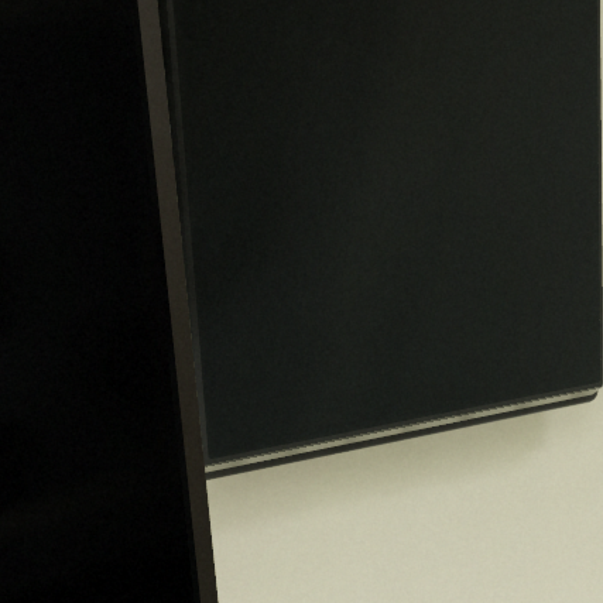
Input: In this picture, how far from the camera is the surface at (269, 283)? Report lengths in mm. Just the number.
Output: 279
Input: In this picture, how far from the camera is the surface at (353, 602)? Report lengths in mm. Just the number.
Output: 334
Input: In this picture, how far from the camera is the surface at (356, 225)? Report lengths in mm. Just the number.
Output: 286
Input: In this picture, how far from the camera is the surface at (312, 472)? Report lengths in mm. Just the number.
Output: 324
Input: In this picture, how far from the camera is the surface at (154, 417)? Report lengths in mm. Just the number.
Output: 135
Input: In this picture, how far from the camera is the surface at (278, 309)? Report lengths in mm. Just the number.
Output: 280
